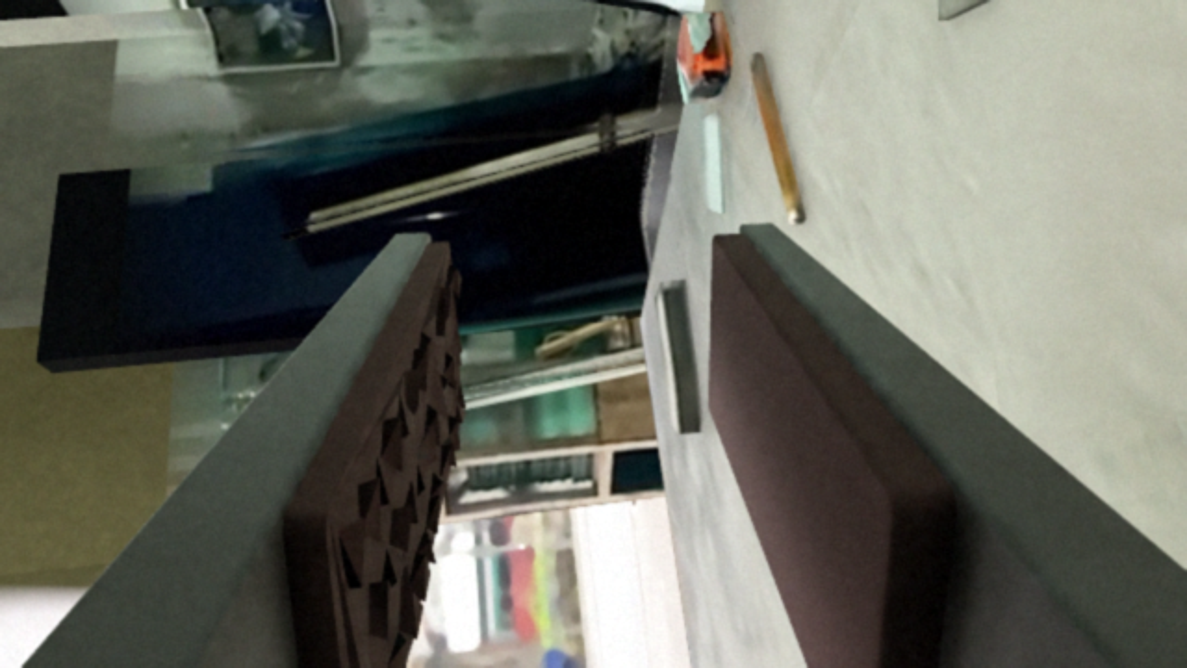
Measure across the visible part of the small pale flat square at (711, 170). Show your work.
Real span ≈ 8.8 cm
Edges: (709, 115), (714, 211)
Apparent span = √((714 − 709)² + (211 − 115)²) = 96 px
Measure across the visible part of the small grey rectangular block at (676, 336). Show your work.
Real span ≈ 17.5 cm
Edges: (669, 280), (688, 433)
Apparent span = √((688 − 669)² + (433 − 280)²) = 154 px
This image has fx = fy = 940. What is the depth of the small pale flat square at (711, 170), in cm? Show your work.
Distance = focal length × real span ÷ apparent span = 940 × 8.8 ÷ 96 = 86.2 cm
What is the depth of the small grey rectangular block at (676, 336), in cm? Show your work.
Distance = focal length × real span ÷ apparent span = 940 × 17.5 ÷ 154 = 106.8 cm
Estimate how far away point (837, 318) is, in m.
0.07
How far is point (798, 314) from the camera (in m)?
0.07
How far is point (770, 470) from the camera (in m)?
0.07
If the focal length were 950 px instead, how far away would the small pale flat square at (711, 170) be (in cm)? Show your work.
Distance = focal length × real span ÷ apparent span = 950 × 8.8 ÷ 96 = 87.1 cm
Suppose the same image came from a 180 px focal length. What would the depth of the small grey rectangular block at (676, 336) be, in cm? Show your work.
Distance = focal length × real span ÷ apparent span = 180 × 17.5 ÷ 154 = 20.5 cm
